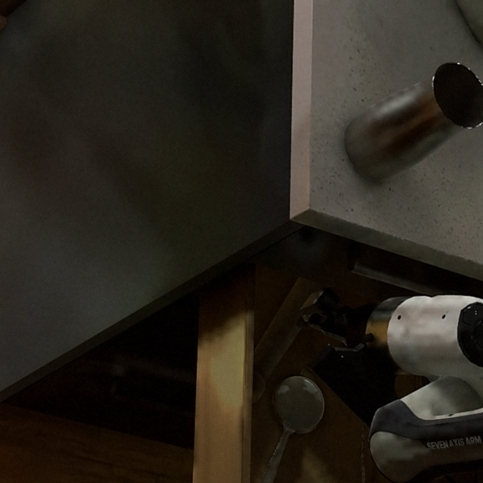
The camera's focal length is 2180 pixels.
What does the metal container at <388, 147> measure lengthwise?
17 cm.
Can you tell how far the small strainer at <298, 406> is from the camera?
Depth: 268 cm.
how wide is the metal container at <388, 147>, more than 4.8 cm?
yes
